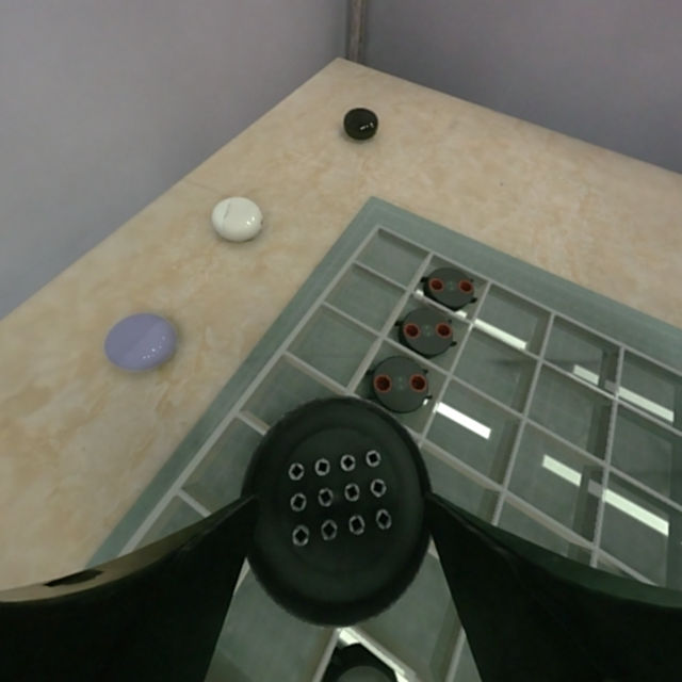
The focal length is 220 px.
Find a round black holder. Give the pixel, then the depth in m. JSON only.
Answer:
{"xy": [367, 561], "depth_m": 0.120}

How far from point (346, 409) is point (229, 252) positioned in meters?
0.205

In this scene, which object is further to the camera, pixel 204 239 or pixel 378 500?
pixel 204 239

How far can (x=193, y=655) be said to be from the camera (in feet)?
0.209

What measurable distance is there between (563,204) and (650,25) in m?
0.247

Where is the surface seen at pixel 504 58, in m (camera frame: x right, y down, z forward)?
(0.261, -0.451, 0.358)

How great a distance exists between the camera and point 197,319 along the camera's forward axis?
0.682 ft

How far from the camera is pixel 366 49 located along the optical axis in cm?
42.8

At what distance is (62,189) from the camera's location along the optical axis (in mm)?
210

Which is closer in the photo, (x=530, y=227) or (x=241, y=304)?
(x=241, y=304)

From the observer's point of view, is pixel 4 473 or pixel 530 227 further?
pixel 530 227

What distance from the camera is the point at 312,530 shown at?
4.86 inches

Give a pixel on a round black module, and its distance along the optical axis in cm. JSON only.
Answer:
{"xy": [390, 392], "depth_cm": 17.3}

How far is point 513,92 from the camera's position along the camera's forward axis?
0.380m

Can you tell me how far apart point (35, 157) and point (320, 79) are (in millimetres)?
401

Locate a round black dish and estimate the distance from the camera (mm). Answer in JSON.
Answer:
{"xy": [328, 610], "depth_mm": 115}

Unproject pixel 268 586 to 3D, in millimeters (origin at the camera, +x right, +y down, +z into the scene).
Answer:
(-37, 124, 113)

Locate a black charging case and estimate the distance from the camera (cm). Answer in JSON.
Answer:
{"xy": [354, 118], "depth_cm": 29.9}

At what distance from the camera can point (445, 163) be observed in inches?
12.11

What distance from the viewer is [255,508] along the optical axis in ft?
0.353

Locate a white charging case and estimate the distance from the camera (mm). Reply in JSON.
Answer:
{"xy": [243, 218], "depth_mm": 227}

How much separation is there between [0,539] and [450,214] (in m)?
0.471
